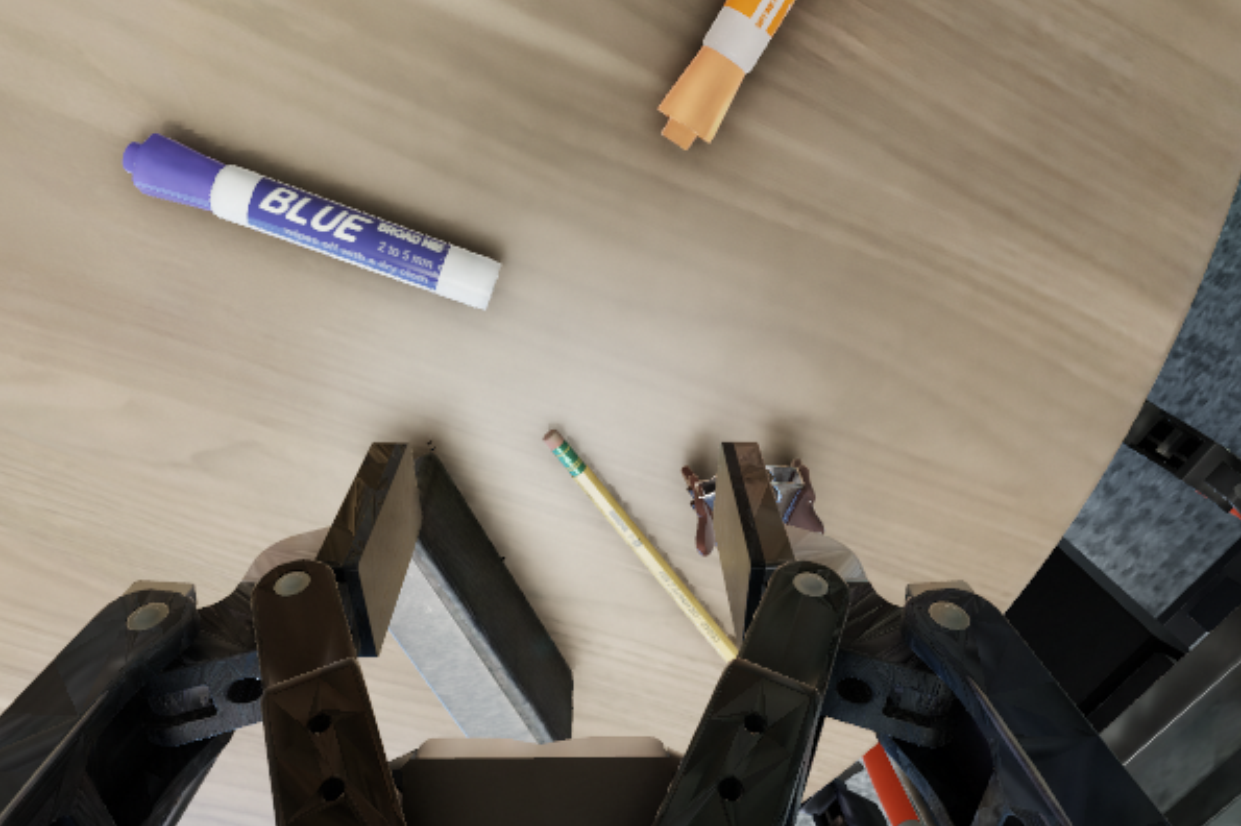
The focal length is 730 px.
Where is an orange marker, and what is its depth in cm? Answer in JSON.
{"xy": [745, 28], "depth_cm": 21.6}
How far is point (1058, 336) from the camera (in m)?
0.276
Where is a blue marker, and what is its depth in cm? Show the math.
Location: (380, 255)
Edge pixels: (213, 186), (493, 286)
Size in the image = √((493 − 213)² + (286 − 186)²) = 297 px
Physical size ≈ 9.2 cm
Distance = focal length × physical size ÷ size in the image = 730 × 9.2 ÷ 297 = 22.6 cm
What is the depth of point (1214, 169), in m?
0.254
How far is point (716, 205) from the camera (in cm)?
25.3
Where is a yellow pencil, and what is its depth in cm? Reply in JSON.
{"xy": [616, 520], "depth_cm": 29.2}
